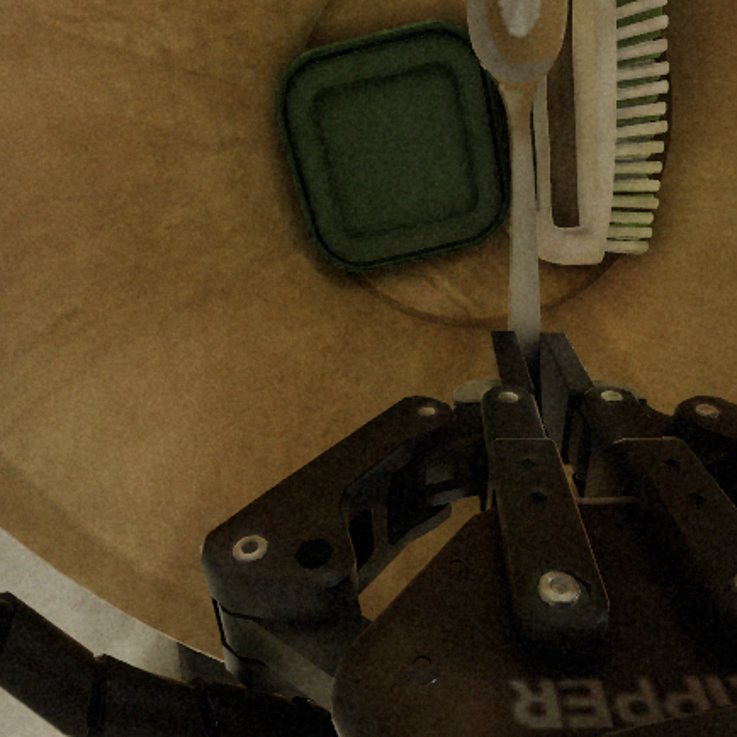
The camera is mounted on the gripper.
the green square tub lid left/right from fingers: 2.5cm to the left
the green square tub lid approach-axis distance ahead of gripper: 9.7cm
